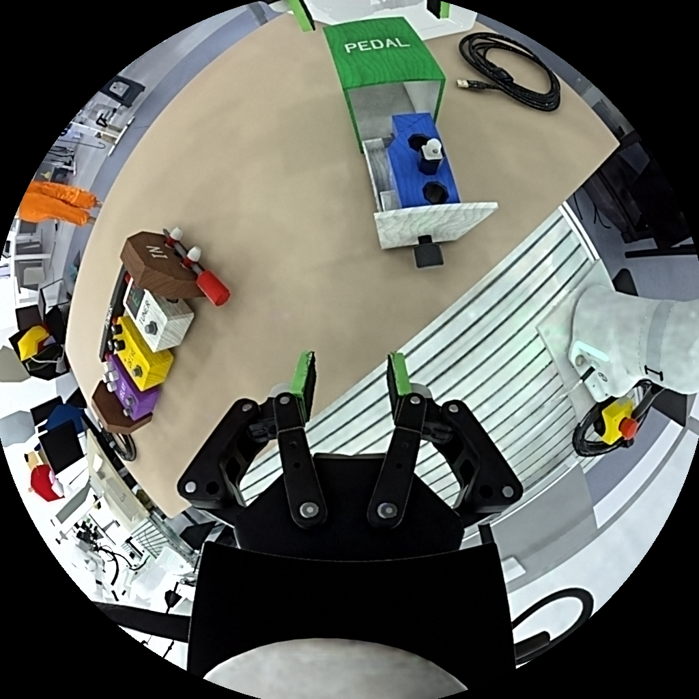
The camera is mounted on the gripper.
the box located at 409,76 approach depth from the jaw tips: 2.1 inches.
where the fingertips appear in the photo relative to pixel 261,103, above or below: Below.
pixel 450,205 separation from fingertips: 4.5 inches.
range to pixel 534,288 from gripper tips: 14.1 inches.
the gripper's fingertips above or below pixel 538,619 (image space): Above.
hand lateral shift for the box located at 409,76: 1.5 inches to the right.
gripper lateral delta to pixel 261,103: 4.6 inches to the left.
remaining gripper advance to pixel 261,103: 8.4 inches.
